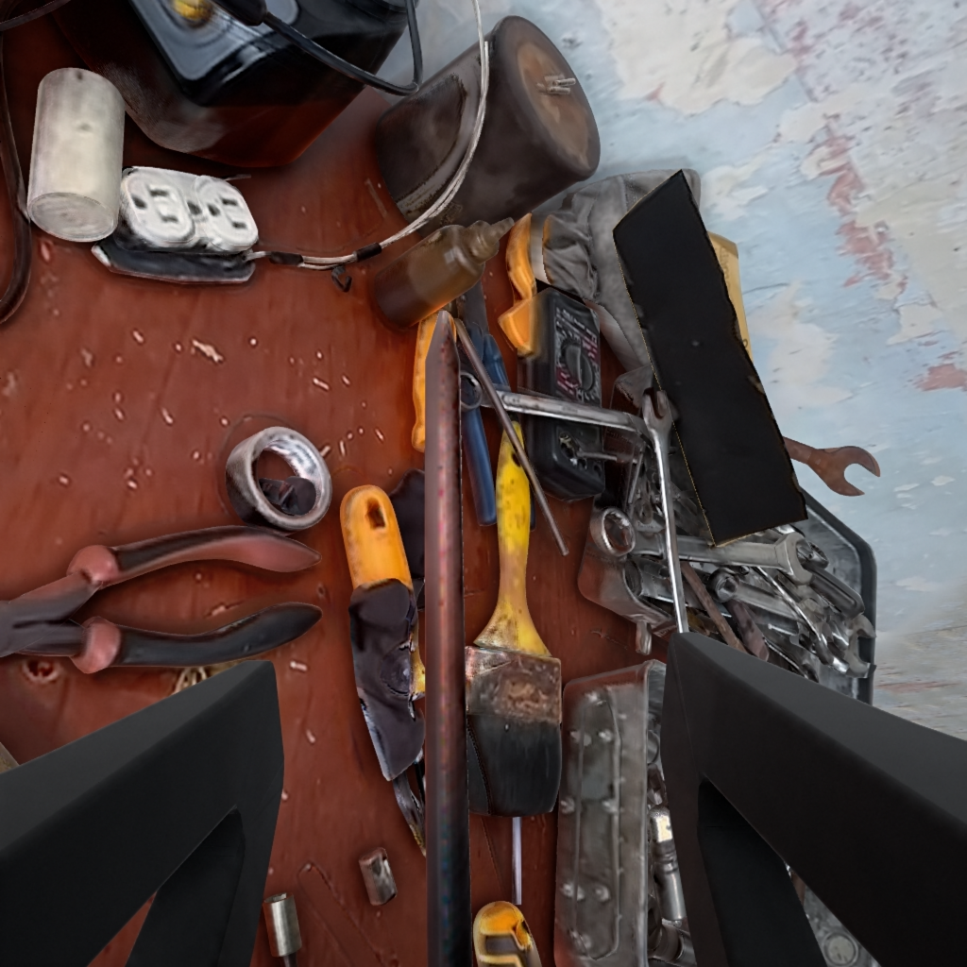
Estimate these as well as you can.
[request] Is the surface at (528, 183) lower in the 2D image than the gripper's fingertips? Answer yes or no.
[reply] No.
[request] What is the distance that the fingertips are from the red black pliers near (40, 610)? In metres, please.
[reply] 0.237
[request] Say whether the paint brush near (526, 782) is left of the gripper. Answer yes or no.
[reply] No.
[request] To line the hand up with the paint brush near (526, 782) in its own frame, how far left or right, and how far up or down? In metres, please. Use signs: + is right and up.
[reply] 0.023, -0.246
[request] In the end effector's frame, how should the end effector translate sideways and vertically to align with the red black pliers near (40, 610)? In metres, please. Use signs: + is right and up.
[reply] -0.140, -0.086
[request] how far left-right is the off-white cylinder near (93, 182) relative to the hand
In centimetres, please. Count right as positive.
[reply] -14.1
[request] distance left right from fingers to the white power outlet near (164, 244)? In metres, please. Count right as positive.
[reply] -0.126
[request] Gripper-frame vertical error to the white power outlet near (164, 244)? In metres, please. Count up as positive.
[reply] 0.015
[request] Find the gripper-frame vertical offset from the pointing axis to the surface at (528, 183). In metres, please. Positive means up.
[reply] 0.032
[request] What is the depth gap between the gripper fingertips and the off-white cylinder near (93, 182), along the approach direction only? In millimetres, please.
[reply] 261
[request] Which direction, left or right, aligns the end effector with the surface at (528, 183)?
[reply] right
